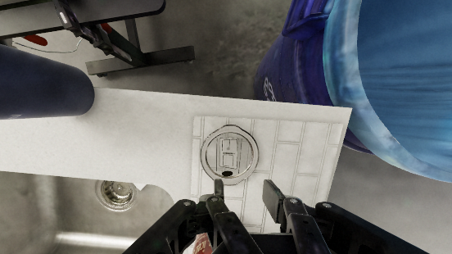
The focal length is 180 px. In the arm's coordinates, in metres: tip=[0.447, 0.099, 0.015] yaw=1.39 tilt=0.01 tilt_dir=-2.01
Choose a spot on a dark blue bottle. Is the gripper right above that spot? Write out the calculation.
Dark blue bottle: pixel (22, 75)
Where the gripper would land: (230, 157)
Error right in the image ~ -0.205 m
Error up in the image ~ 0.101 m
Image right, in the arm's axes = (cos(yaw), sin(yaw)) = (cos(1.39), sin(1.39)) = (0.180, 0.984)
Image up, in the arm's axes = (-sin(yaw), cos(yaw)) = (-0.984, 0.180)
Move = error right * image right + error up * image up = -0.205 * (0.180, 0.984) + 0.101 * (-0.984, 0.180) = (-0.136, -0.184) m
Goal = tip + move = (0.447, 0.099) + (-0.136, -0.184) = (0.311, -0.085) m
Length of the move = sqrt((-0.136)**2 + (-0.184)**2) = 0.229 m
Lined up (within 0.02 m)? 0.229 >= 0.02, so no
